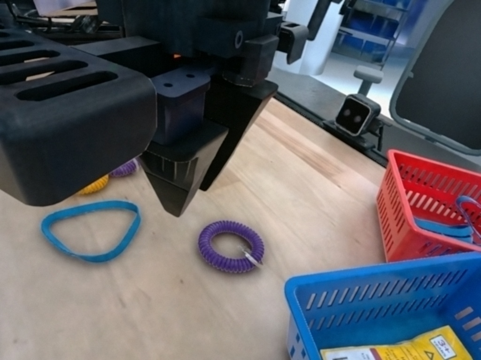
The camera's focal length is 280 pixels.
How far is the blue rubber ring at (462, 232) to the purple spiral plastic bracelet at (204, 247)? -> 22.4 centimeters
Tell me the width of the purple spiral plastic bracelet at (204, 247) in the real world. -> 5.0 centimeters
